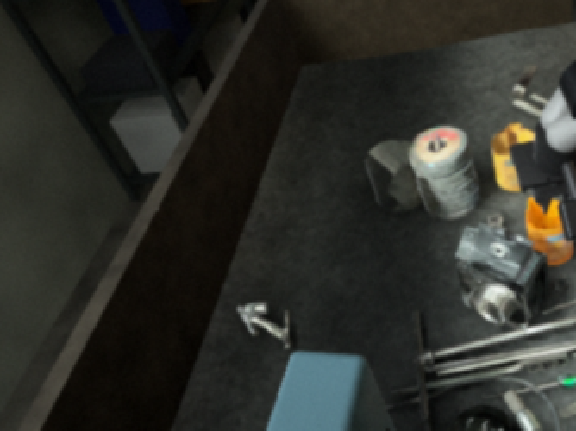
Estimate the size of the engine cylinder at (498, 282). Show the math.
Physical size ≈ 12.3 cm
Edges: (485, 320), (515, 234)
Apparent size = √((515 - 485)² + (320 - 234)²) = 91 px
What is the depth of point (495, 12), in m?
1.276
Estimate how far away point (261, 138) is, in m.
1.125
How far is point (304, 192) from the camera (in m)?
1.057
